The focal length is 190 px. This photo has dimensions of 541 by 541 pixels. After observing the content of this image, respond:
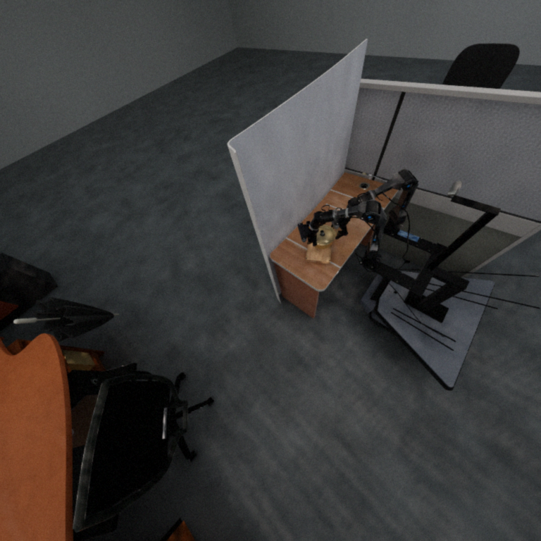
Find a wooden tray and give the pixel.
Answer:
(325,258)

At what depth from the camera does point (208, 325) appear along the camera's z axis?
1951 millimetres

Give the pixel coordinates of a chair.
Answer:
(143, 417)

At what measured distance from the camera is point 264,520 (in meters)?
1.249

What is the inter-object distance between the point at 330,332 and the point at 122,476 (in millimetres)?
1525

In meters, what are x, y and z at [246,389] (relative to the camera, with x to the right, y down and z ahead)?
(-0.199, 1.007, 1.624)

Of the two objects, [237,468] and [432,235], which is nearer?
[237,468]

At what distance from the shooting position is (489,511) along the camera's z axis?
1.134 meters

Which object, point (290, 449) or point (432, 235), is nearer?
point (290, 449)

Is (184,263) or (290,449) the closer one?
(290,449)

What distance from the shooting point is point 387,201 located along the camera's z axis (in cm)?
144.0

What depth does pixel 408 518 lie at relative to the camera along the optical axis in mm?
1166

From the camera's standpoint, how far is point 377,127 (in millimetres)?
1298

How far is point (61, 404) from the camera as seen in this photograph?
1.076 meters

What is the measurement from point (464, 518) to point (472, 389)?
72.8 centimetres

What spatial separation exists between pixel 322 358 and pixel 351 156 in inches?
66.53

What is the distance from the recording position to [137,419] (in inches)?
36.05

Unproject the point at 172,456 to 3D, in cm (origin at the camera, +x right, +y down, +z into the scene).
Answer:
(-52.1, 98.4, 102.1)

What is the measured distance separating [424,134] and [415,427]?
6.384ft
